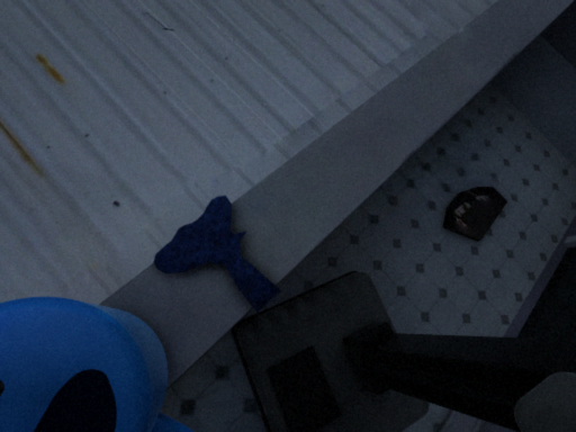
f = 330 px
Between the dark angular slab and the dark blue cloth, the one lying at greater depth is the dark angular slab.
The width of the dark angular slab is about 8 inches.
